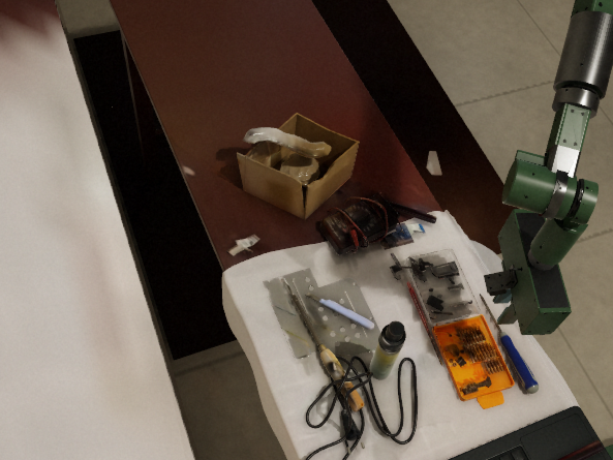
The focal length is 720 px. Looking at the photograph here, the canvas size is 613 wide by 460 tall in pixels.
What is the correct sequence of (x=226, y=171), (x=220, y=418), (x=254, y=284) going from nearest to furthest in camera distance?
(x=254, y=284) < (x=226, y=171) < (x=220, y=418)

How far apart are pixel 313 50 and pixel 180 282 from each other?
811 mm

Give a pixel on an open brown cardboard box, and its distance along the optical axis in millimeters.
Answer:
(306,174), 1245 millimeters

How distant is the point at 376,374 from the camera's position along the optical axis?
1.079 meters

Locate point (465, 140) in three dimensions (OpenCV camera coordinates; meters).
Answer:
(0.518, -0.293, 2.339)

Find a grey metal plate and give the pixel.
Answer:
[279, 296]

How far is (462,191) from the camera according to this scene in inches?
87.63

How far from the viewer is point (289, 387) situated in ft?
3.536

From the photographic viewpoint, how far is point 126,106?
2295 mm

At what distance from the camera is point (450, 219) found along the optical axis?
4.144 feet

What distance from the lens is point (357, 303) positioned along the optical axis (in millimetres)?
1158

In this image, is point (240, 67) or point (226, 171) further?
point (240, 67)

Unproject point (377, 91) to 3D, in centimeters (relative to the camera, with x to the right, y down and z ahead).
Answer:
(24.0, -46.6, 242.1)

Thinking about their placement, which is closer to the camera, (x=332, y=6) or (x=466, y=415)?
(x=466, y=415)

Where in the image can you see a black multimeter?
[339, 241]

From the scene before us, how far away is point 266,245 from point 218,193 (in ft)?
0.430

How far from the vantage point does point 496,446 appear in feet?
3.376

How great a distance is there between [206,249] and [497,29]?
1404mm

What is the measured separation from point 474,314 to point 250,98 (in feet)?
1.908

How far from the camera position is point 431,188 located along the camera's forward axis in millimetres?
2222

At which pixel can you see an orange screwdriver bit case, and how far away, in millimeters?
(470,325), 1154 millimeters
